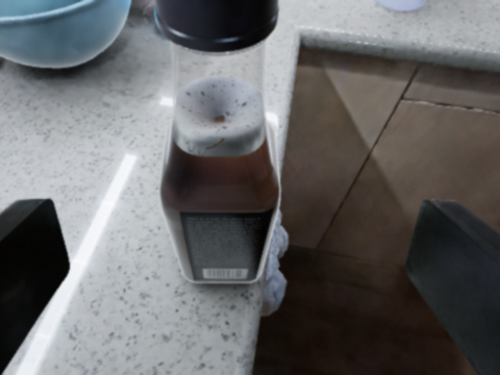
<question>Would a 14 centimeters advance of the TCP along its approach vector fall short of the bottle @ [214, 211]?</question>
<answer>No</answer>
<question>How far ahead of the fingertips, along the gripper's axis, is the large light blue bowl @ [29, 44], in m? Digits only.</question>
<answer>0.272</answer>
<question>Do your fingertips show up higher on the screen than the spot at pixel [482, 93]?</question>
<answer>No</answer>
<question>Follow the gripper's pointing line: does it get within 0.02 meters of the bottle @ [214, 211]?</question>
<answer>No</answer>
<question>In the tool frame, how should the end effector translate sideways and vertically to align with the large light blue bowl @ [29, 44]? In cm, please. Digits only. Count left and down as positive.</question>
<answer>[20.0, -3.9]</answer>
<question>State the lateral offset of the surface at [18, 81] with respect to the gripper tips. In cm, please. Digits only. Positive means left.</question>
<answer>25.7</answer>
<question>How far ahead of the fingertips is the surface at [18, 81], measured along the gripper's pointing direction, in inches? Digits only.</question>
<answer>13.0</answer>
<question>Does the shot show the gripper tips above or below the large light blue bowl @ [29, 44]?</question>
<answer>Below</answer>
